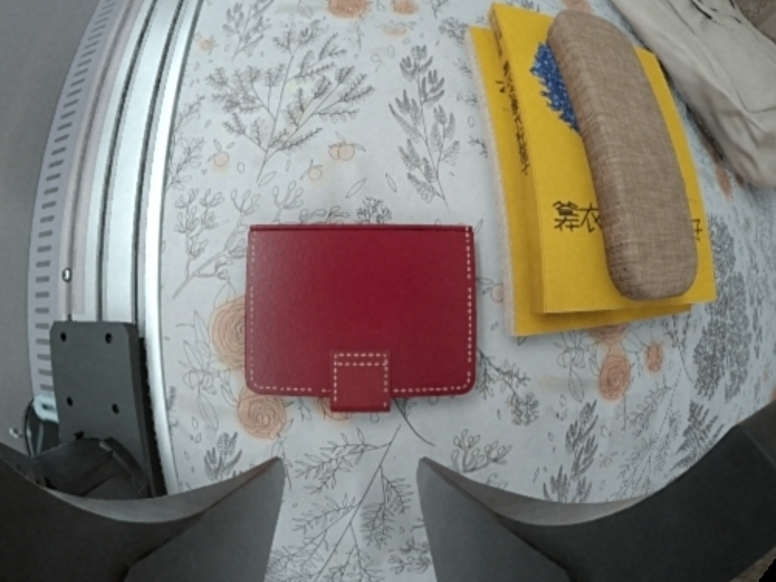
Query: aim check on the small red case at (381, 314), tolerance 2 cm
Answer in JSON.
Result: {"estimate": false}
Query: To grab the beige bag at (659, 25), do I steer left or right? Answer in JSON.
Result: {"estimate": "right"}
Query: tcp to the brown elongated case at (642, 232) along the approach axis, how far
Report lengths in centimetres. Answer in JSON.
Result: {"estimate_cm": 4.2}
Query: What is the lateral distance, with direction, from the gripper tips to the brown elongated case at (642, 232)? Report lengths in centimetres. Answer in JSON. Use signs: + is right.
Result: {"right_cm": 13.0}
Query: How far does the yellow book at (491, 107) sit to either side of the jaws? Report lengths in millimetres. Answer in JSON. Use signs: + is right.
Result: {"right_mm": 76}
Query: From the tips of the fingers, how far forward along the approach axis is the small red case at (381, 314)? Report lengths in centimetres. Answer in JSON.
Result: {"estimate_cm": 5.9}
